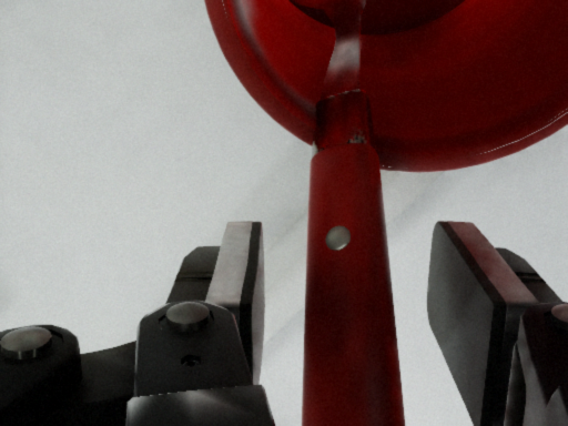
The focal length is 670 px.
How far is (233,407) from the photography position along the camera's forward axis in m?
0.057

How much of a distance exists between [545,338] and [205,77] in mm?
159

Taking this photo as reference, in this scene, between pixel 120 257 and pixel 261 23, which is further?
pixel 120 257

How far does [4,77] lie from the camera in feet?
0.703

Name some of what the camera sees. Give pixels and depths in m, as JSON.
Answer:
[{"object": "red handled utensil", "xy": [354, 216], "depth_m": 0.124}]

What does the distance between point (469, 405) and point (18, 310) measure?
0.213 meters

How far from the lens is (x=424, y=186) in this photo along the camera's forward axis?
0.209m

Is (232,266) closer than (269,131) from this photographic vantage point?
Yes

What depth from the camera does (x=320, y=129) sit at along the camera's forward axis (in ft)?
0.454

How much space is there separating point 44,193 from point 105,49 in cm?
6.0

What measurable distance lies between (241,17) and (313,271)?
0.168 feet

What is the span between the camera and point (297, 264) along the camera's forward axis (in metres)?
0.228

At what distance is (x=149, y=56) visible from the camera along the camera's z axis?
0.211 meters

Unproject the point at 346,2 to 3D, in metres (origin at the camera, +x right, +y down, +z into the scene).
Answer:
(0.015, -0.050, 0.160)

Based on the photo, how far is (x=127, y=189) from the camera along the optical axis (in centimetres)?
23.7

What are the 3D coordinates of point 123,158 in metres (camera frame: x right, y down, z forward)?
(-0.055, -0.019, 0.231)

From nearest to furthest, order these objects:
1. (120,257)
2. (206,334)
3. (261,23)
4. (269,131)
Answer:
1. (206,334)
2. (261,23)
3. (269,131)
4. (120,257)

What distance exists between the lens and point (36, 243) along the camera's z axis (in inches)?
9.82
